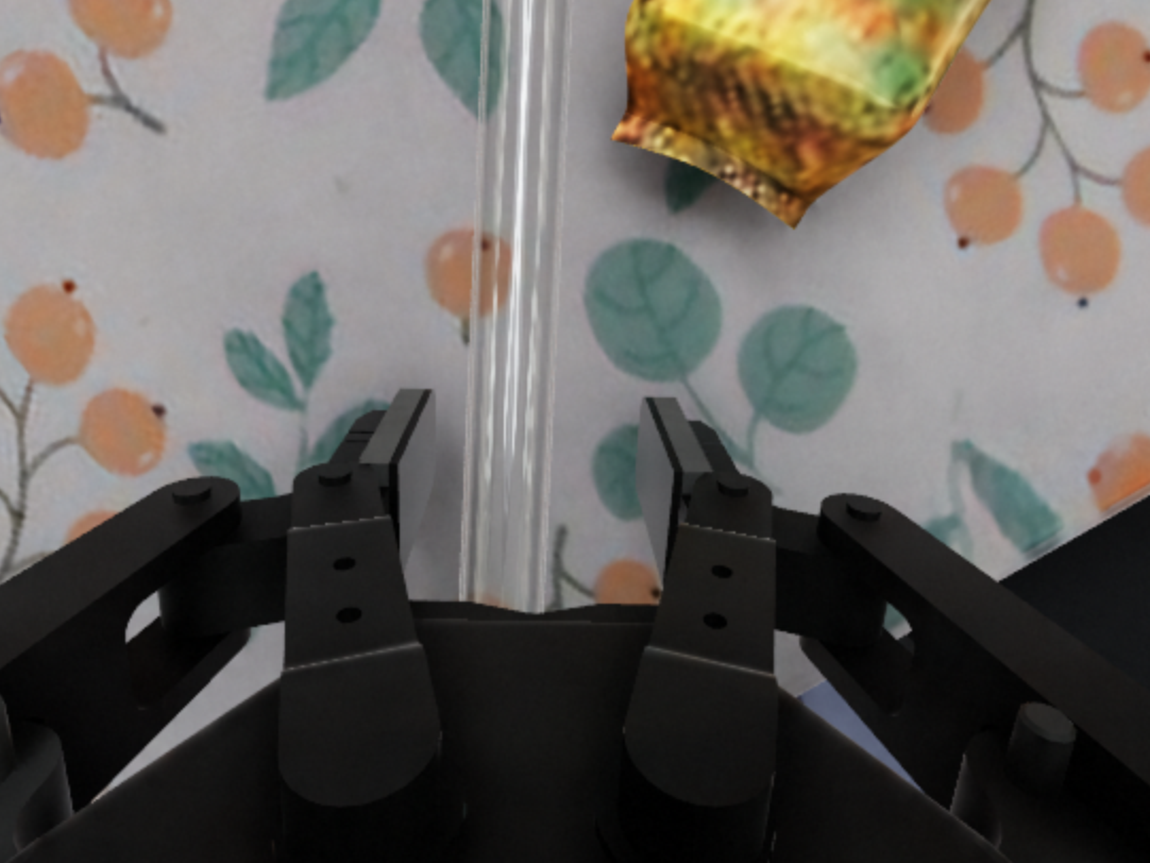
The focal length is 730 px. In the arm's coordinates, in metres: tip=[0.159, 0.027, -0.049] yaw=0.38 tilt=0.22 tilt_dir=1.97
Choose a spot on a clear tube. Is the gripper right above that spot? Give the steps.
Clear tube: at (540, 37)
Going straight down, the gripper lands at: (537, 436)
Gap right in the picture ~ -0.002 m
Gap up in the picture ~ 0.085 m
Picture right, in the arm's axes = (cos(yaw), sin(yaw)) = (cos(0.38), sin(0.38)) = (0.929, 0.371)
Picture up, in the arm's axes = (-sin(yaw), cos(yaw)) = (-0.371, 0.929)
Move = gap right * picture right + gap up * picture up = -0.002 * (0.929, 0.371) + 0.085 * (-0.371, 0.929) = (-0.033, 0.078) m
Target = tip + move = (0.159, 0.027) + (-0.033, 0.078) = (0.126, 0.105) m
Distance to move = sqrt((-0.033)**2 + 0.078**2) = 0.085 m
Lined up (within 0.02 m)? 0.085 >= 0.02, so no
